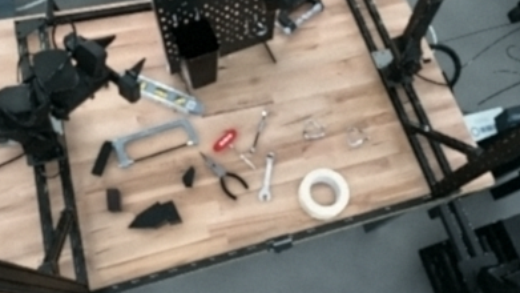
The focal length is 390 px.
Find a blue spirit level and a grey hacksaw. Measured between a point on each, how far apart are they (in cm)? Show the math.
Blue spirit level: at (165, 99), depth: about 101.2 cm
Grey hacksaw: at (104, 159), depth: about 93.8 cm
Gap in the image plane: about 20.2 cm
Depth gap = 101.2 - 93.8 = 7.4 cm
Straight-line distance = sqrt(gap in the image plane^2 + depth gap^2) = sqrt(20.2^2 + 7.4^2) = 21.5 cm
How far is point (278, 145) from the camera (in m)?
1.024
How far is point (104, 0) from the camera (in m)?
2.004
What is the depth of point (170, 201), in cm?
90.1
